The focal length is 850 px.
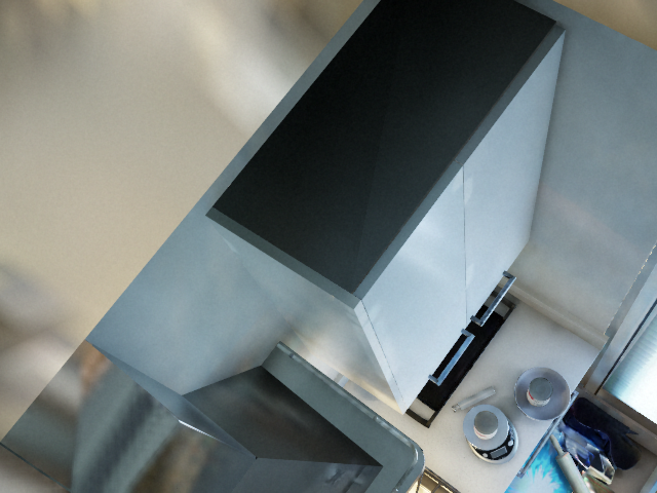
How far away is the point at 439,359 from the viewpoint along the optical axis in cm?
237.1

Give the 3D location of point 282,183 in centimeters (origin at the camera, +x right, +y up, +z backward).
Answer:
(-8.0, 11.1, -148.7)

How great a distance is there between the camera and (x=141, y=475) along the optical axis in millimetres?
1301

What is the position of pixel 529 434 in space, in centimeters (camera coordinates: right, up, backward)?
(65.5, -61.5, -279.4)

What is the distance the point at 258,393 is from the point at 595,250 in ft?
3.136

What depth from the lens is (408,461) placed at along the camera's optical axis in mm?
2033

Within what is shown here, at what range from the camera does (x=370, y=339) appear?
1.588 metres

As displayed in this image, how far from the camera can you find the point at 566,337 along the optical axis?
2.887 m

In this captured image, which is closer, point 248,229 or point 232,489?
point 248,229

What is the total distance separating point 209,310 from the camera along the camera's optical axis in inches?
68.07

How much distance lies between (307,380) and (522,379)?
98.6cm

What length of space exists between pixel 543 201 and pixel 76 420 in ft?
4.399

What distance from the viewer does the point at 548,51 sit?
149.9cm

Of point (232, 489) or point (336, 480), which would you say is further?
point (336, 480)

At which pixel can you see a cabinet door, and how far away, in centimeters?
(501, 185), 178.2 centimeters

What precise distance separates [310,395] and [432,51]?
0.962m

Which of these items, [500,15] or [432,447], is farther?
[432,447]

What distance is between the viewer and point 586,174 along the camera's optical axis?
192.2 cm
